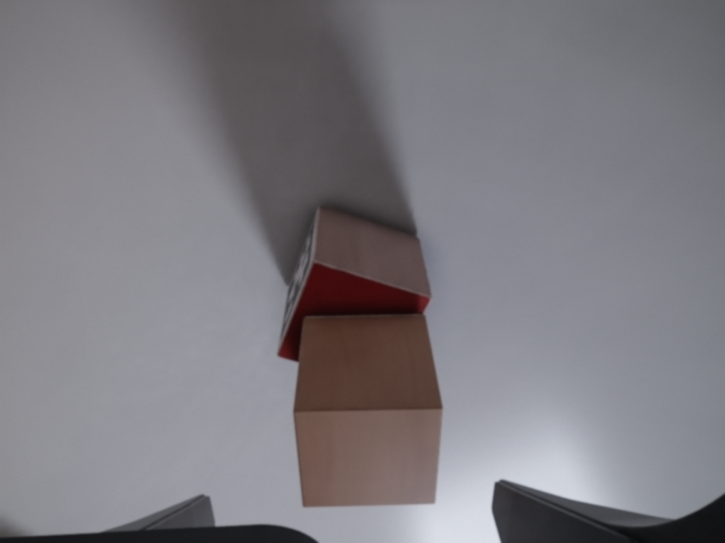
Check which of the spot at column 21, row 254 and the wooden cube at column 351, row 389 is farther from the camera.
[A] the spot at column 21, row 254
[B] the wooden cube at column 351, row 389
-> A
Is the spot at column 342, row 123 located more distant from the camera compared to the spot at column 357, row 491?
[A] No
[B] Yes
-> B
At what distance from the camera does the spot at column 226, row 194 appear?
[A] 14.2 centimetres
[B] 21.0 centimetres
-> B
hey which is further back, the spot at column 28, row 316 or the spot at column 398, row 153
[A] the spot at column 398, row 153
[B] the spot at column 28, row 316
-> B
What's the length of the vector from the spot at column 226, row 194 to the wooden cube at column 351, row 389?
[A] 41.0 centimetres
[B] 19.6 centimetres
[C] 4.5 centimetres
[D] 9.3 centimetres
-> D
I'd like the distance from the camera to the spot at column 168, row 143.
[A] 10.3 centimetres
[B] 20.0 centimetres
-> B
How much distance lies between the spot at column 398, row 153 and the spot at column 342, row 123, point to point, in centimetres?
-> 2.2 centimetres
